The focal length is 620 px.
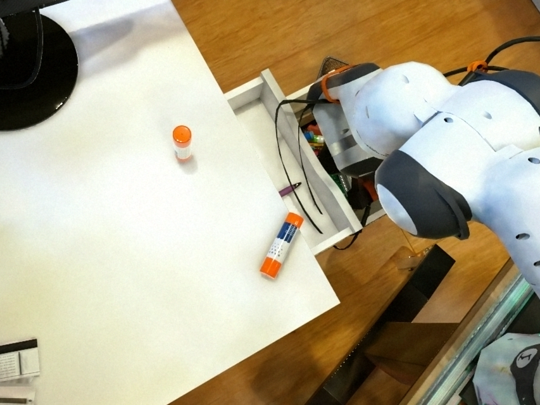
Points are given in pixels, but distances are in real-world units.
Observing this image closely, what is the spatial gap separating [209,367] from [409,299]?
787 mm

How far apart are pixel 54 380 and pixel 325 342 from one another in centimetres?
92.0

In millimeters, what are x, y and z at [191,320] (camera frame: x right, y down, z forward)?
(-117, 177, 923)

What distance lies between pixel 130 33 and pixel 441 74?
0.535 meters

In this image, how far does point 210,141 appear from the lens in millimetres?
981

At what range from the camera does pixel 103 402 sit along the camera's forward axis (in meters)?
0.886

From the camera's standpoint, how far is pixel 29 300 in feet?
2.955

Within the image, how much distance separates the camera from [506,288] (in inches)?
39.20

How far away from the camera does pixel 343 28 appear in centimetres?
186.3

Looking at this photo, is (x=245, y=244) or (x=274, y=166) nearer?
(x=245, y=244)

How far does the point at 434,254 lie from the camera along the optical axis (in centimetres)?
161.5

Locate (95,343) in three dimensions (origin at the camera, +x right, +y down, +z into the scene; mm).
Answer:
(-254, 205, 900)

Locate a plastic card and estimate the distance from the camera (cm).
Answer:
[11, 354], 88.1 cm

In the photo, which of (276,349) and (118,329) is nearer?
(118,329)

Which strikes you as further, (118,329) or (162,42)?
(162,42)

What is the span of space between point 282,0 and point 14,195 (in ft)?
3.879

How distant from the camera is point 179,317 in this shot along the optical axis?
92.2 cm

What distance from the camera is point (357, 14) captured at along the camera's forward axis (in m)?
1.878
